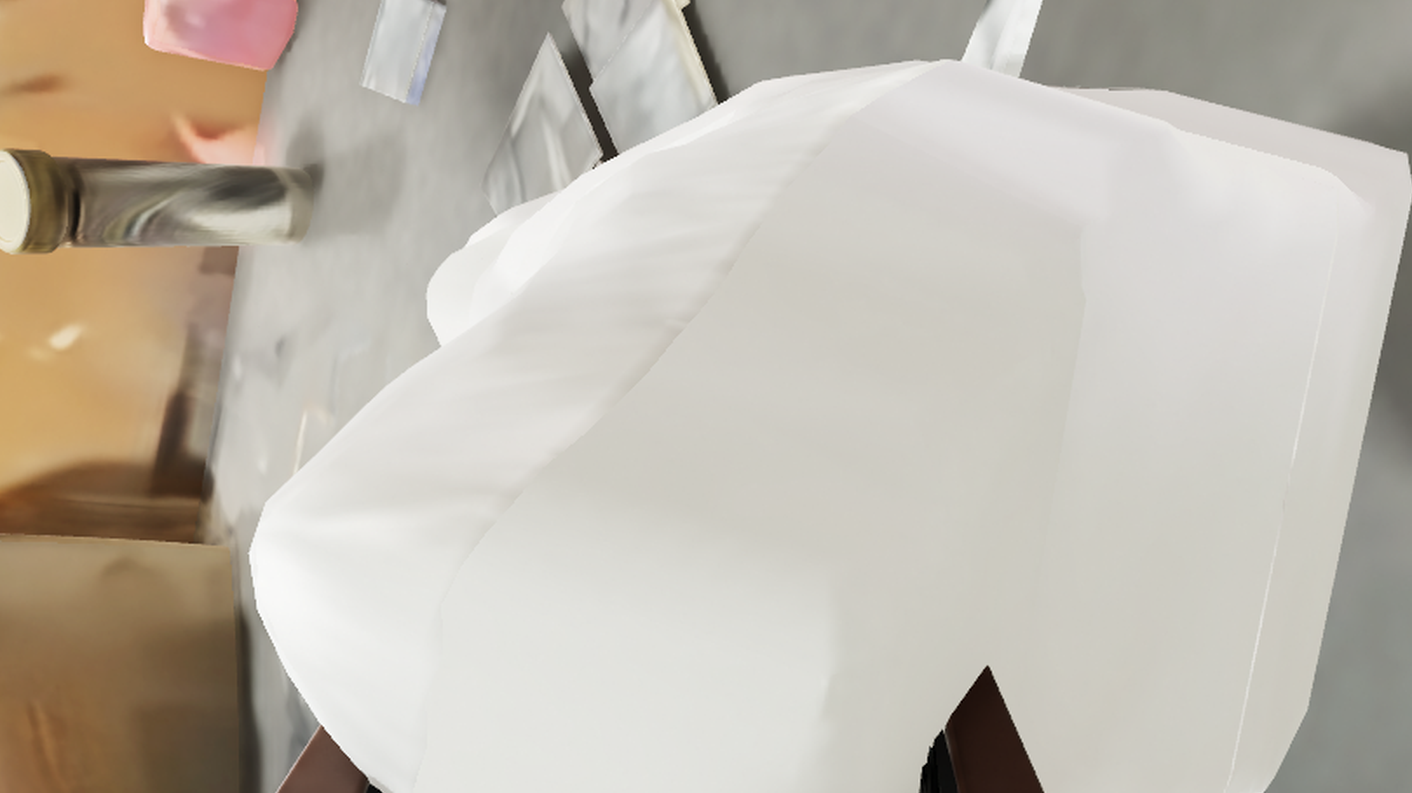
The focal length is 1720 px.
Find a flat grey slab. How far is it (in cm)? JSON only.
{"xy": [400, 23], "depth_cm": 79.5}
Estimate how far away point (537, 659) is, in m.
0.109
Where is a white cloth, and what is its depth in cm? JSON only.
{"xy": [581, 743], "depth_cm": 11.1}
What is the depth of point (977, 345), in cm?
13.1
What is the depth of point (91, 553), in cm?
87.9
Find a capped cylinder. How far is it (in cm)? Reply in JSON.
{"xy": [122, 206], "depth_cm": 79.3}
